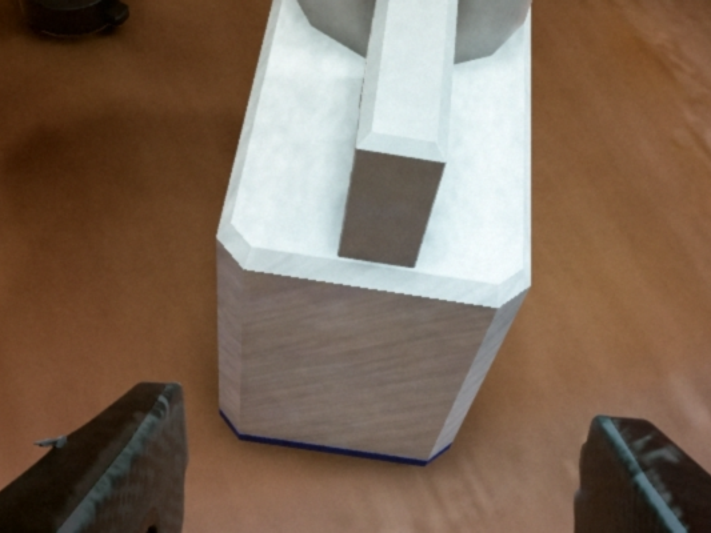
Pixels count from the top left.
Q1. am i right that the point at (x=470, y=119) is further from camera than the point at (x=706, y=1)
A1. No

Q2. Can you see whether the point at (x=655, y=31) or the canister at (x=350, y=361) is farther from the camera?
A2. point at (x=655, y=31)

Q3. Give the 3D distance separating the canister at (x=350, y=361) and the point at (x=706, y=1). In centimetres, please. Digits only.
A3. 23.6

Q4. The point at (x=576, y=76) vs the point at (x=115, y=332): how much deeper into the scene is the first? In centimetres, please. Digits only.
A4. 7.4

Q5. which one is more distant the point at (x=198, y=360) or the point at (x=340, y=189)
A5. point at (x=198, y=360)

